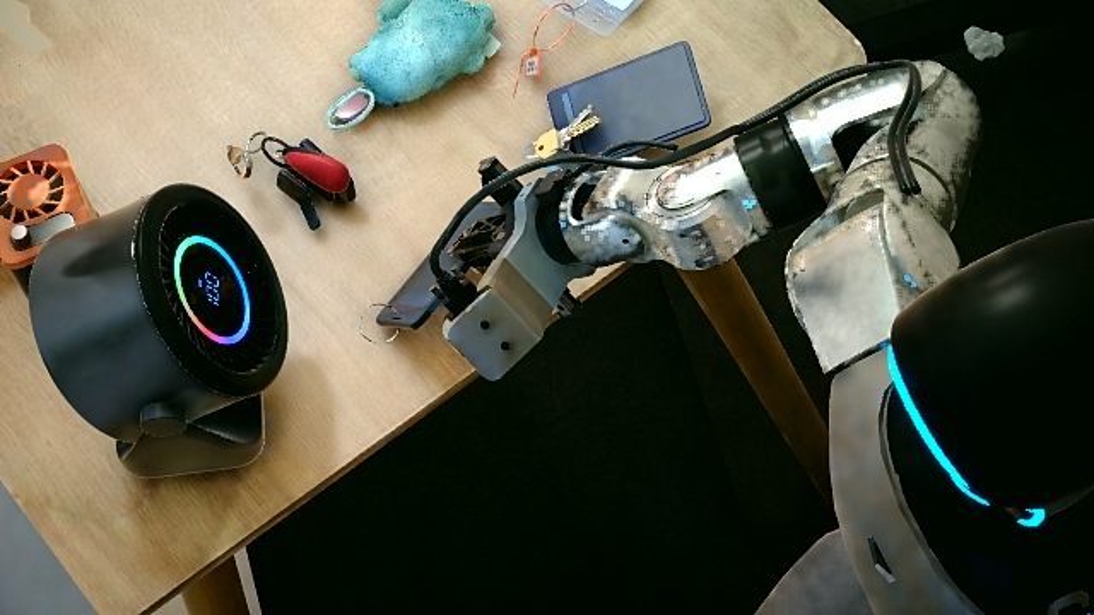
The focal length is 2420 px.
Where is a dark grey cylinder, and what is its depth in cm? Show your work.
Pixel: (142, 340)
Opposite edges: (58, 389), (283, 291)
Span in the image = √((283 - 58)² + (389 - 291)²) = 245 px
True span ≈ 16.4 cm
Depth = focal length · true span / span in the image = 2420 · 16.4 / 245 = 162.0 cm
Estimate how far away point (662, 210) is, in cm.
145.5
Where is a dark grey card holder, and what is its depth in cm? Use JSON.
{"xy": [404, 304], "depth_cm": 163.5}
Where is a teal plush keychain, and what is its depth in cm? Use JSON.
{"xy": [426, 36], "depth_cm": 172.6}
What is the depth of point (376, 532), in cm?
241.2
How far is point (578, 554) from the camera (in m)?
2.38
